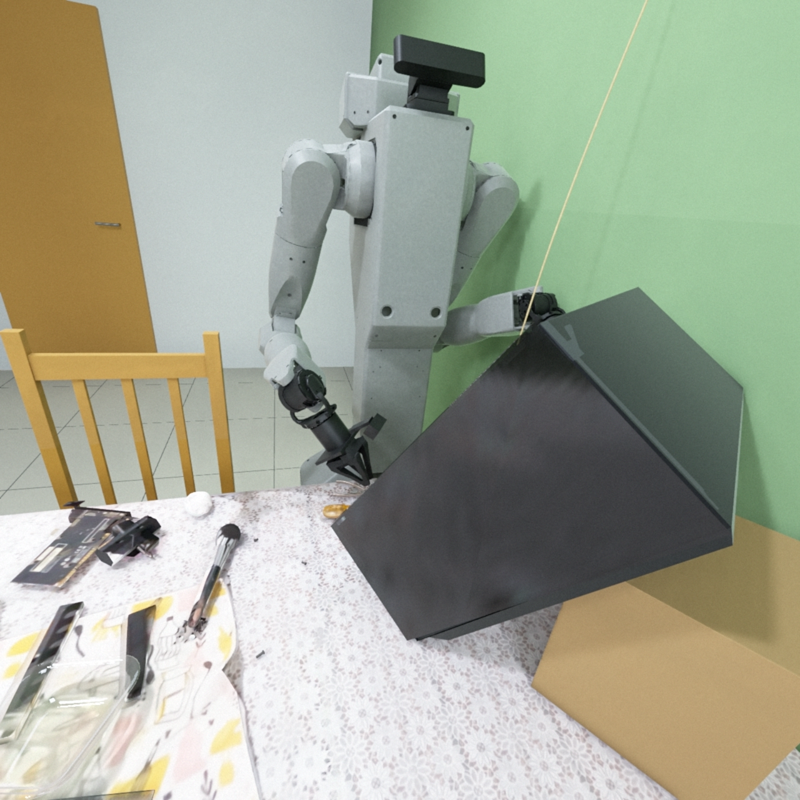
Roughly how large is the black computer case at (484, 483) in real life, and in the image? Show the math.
Physical span ≈ 54.4 cm
Opposite edges: (336, 534), (743, 396)
Apparent span = √((743 − 336)² + (534 − 396)²) = 430 px
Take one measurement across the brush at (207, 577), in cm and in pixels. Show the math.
Physical span ≈ 14.9 cm
Opposite edges: (190, 613), (234, 524)
Apparent span = √((234 − 190)² + (613 − 524)²) = 99 px
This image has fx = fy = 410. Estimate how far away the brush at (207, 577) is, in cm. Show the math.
Distance = focal length × physical span ÷ apparent span = 410 × 14.9 ÷ 99 = 61.7 cm
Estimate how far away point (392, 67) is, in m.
0.91
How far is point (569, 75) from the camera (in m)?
0.86
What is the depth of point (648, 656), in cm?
40.4
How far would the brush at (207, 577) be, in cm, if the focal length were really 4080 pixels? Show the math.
Distance = focal length × physical span ÷ apparent span = 4080 × 14.9 ÷ 99 = 614.1 cm
